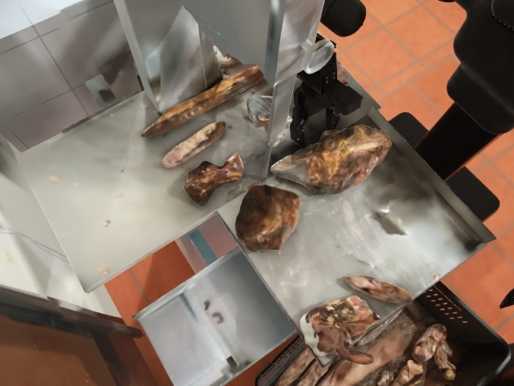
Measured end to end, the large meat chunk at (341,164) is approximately 9.0 inches.
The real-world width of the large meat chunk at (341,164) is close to 5.8 inches.
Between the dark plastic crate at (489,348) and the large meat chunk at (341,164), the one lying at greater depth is the dark plastic crate.
